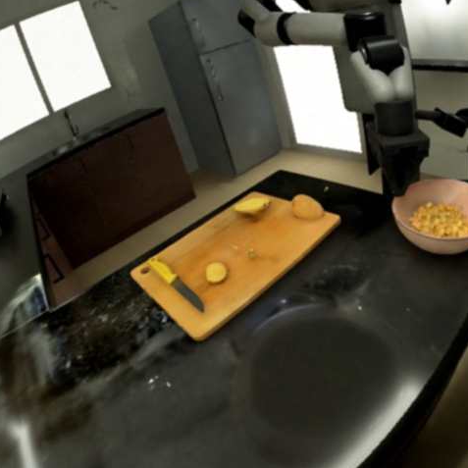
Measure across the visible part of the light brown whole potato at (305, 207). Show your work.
Physical span ~ 5.5 cm
Endpoints: (291, 207), (321, 207)
Span in the image = 321 - 291 = 30 px
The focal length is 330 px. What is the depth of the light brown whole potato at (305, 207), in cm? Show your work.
Depth = focal length * physical span / span in the image = 330 * 5.5 / 30 = 60.5 cm
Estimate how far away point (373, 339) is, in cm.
32.6
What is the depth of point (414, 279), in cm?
37.4
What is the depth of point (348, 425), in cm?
25.1
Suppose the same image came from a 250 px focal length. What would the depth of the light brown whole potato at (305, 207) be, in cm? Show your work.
Depth = focal length * physical span / span in the image = 250 * 5.5 / 30 = 45.8 cm
